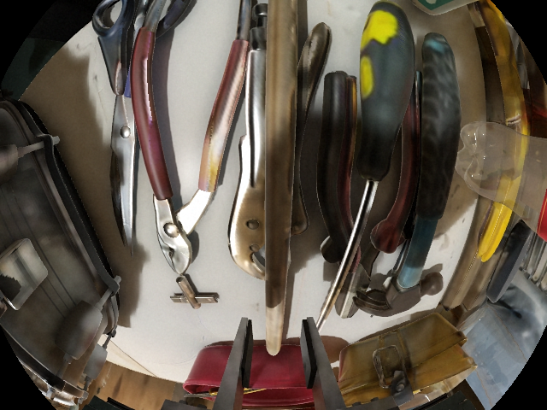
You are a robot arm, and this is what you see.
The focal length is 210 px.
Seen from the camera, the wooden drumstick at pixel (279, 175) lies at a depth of 9.9 centimeters.
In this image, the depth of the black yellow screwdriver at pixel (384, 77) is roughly 7.3 centimeters.
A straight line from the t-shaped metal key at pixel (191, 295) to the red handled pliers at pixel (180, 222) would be 7.5 centimeters long.
